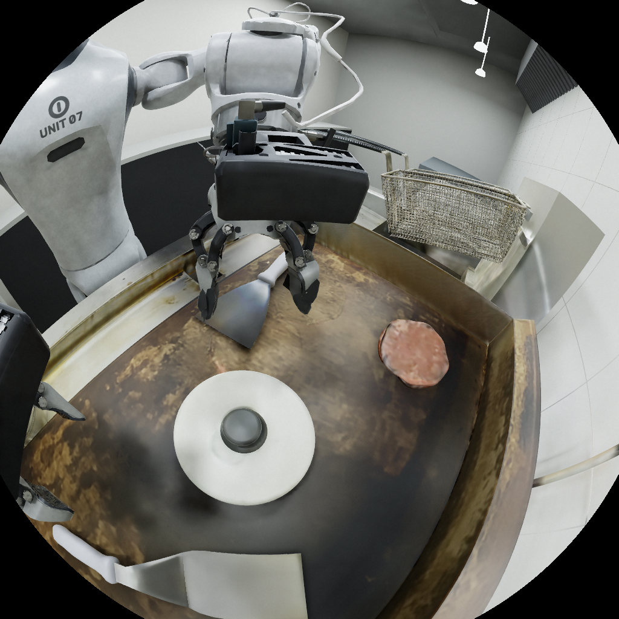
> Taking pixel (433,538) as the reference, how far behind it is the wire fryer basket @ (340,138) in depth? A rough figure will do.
Around 0.34 meters.
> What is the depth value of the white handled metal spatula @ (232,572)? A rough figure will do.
Around 0.14 meters.
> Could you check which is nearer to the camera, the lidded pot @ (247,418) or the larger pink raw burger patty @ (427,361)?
The lidded pot.
